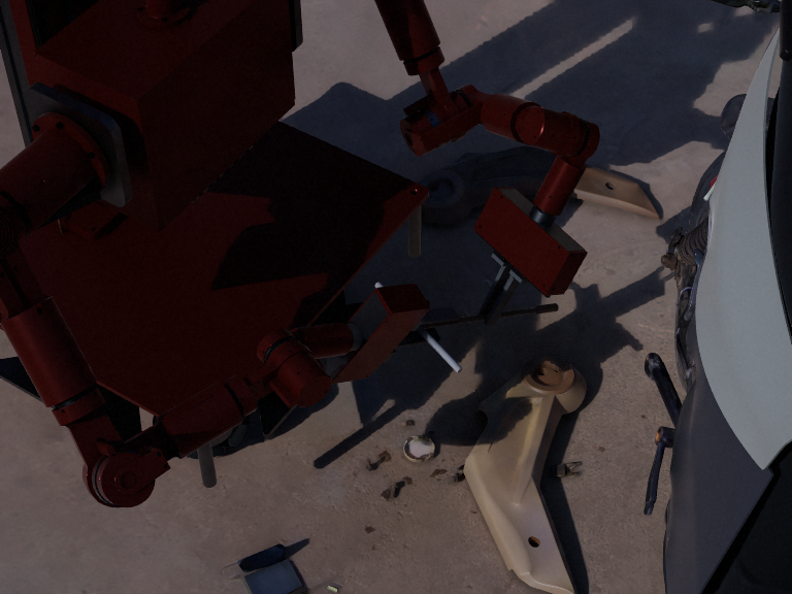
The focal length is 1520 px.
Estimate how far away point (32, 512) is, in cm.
224.4
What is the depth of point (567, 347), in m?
2.45
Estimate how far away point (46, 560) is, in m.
2.19
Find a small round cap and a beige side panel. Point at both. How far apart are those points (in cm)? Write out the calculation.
Small round cap: pixel (417, 443), depth ≈ 232.6 cm
Beige side panel: pixel (512, 462), depth ≈ 225.5 cm
Gap across the image ≈ 14.1 cm
Depth gap = 232.6 - 225.5 = 7.1 cm
Distance = √(gap across the image² + depth gap²) = √(14.1² + 7.1²) = 15.8 cm
